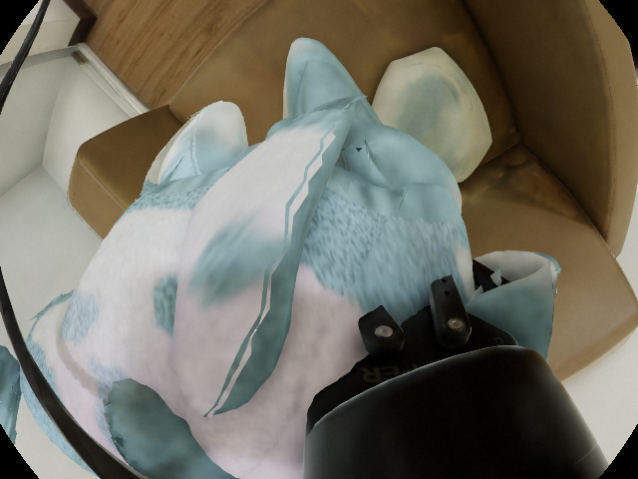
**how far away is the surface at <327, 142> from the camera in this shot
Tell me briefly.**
7.0 centimetres or so.

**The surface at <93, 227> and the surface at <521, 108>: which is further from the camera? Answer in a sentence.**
The surface at <521, 108> is further.

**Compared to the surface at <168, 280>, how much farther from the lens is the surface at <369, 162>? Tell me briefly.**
Around 3.3 centimetres deeper.

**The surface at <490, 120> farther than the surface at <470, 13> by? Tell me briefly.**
11.7 centimetres farther.

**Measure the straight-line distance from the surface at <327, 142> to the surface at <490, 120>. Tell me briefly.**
About 49.2 centimetres.

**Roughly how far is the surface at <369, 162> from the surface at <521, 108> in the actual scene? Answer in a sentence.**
I get 47.5 centimetres.

